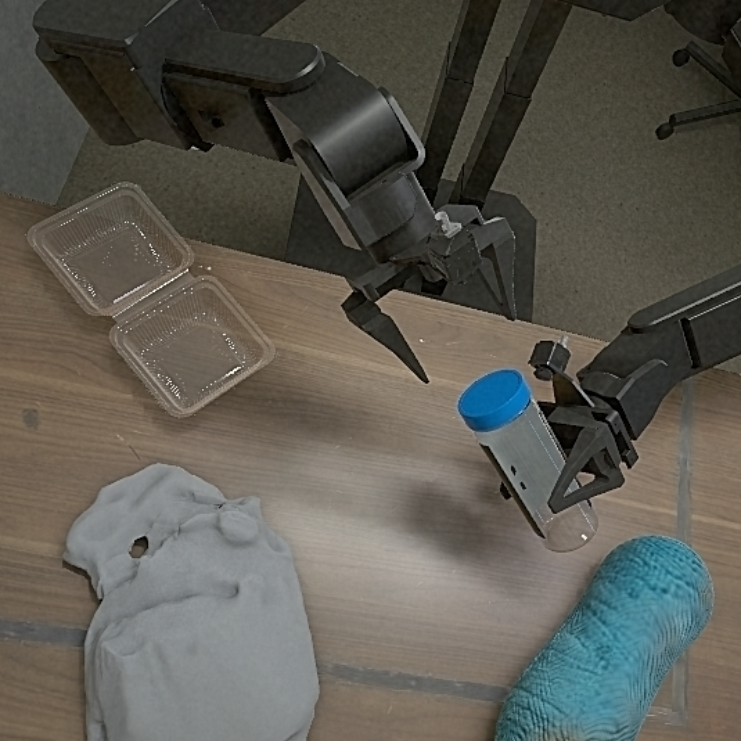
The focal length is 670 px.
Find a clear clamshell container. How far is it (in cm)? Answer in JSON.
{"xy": [168, 310], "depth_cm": 75.3}
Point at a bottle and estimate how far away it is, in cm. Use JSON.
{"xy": [527, 467], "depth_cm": 58.9}
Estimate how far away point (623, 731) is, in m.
0.644
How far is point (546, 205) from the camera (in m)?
2.074
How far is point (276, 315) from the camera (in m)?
0.813
